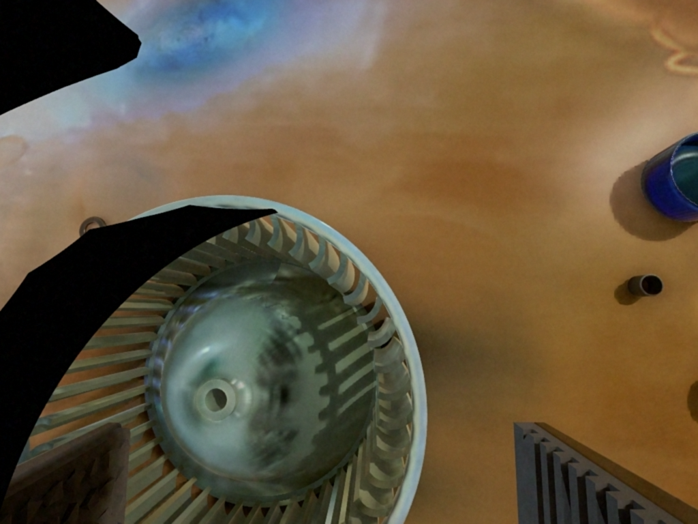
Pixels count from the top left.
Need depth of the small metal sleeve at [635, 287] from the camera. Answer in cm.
16.9
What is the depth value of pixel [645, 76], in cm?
19.0
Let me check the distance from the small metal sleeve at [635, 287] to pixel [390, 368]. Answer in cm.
13.8
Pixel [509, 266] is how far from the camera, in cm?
18.1
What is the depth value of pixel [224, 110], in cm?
20.6
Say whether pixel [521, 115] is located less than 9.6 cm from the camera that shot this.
No.
